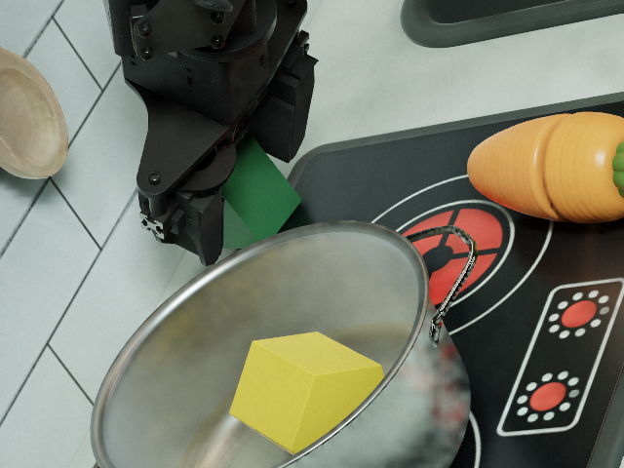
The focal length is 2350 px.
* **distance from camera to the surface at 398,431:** 0.707m
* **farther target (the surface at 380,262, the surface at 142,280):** the surface at 142,280
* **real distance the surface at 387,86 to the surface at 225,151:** 0.137m
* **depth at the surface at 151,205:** 0.813m
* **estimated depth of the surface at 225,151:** 0.823m
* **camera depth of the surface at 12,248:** 0.837m
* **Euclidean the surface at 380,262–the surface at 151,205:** 0.092m
